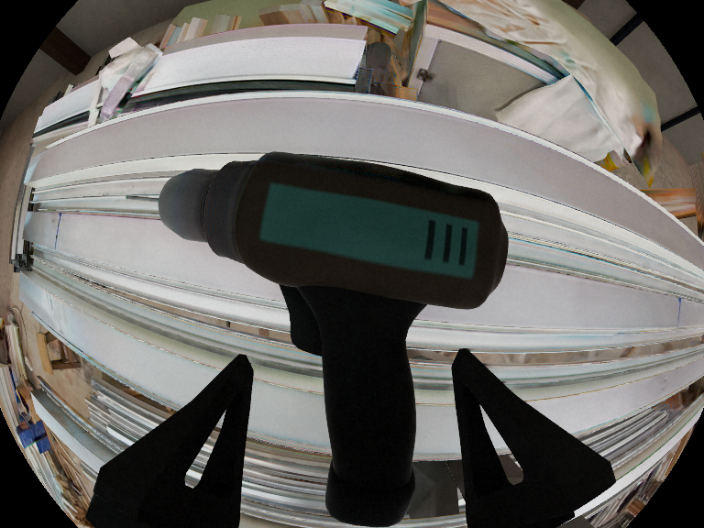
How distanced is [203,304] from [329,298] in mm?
124

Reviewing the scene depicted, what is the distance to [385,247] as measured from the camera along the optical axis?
8.8cm

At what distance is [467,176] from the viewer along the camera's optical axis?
12.9 centimetres

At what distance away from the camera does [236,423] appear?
0.276 ft

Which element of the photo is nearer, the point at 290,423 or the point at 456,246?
the point at 456,246

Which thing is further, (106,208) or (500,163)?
(106,208)

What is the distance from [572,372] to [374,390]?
213 mm

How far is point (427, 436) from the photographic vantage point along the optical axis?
0.465ft

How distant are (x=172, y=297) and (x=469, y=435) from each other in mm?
211

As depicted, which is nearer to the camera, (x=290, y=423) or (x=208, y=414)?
(x=208, y=414)

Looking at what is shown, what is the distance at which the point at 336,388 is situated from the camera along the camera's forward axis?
104 millimetres

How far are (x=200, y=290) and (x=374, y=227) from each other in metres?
0.149

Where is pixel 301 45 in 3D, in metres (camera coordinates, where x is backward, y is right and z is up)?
(-0.247, -0.064, 0.277)

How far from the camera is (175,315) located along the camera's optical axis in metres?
0.165

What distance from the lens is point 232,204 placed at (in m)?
0.095

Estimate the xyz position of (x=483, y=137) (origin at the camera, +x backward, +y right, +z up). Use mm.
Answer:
(-130, 79, 75)

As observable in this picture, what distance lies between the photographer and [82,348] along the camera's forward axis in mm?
143
